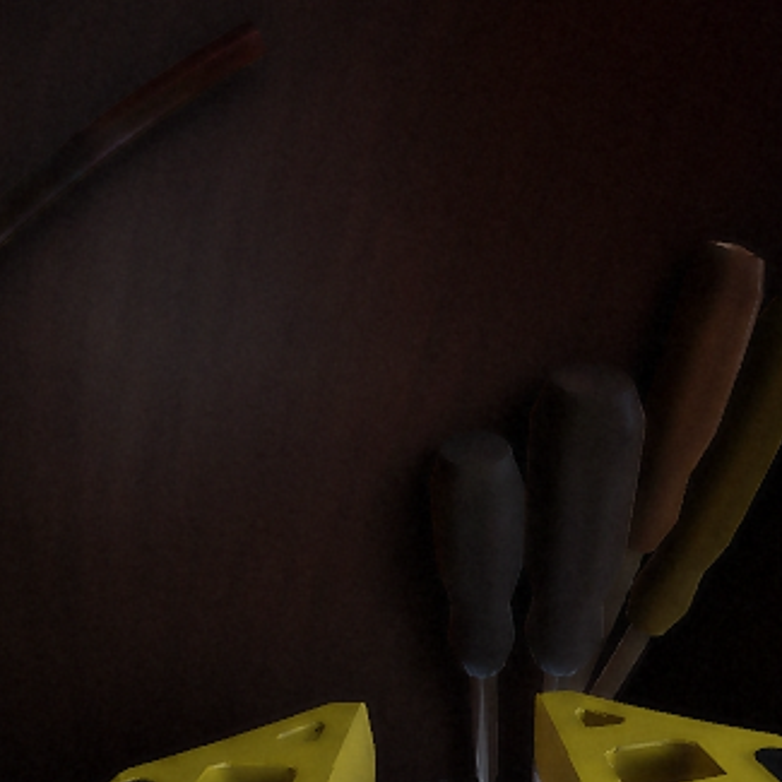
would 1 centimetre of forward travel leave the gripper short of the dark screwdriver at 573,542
yes

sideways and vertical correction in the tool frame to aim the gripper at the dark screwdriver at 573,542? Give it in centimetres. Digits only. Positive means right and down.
[2.2, -1.6]

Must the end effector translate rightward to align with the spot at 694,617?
yes

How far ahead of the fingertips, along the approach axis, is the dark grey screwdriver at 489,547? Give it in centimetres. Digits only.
2.3

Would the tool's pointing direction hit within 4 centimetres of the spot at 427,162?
no

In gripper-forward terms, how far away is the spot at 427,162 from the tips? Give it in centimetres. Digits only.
2.9

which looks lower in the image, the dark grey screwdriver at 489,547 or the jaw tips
the jaw tips

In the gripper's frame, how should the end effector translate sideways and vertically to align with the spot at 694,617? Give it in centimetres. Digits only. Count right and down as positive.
[6.5, 2.9]

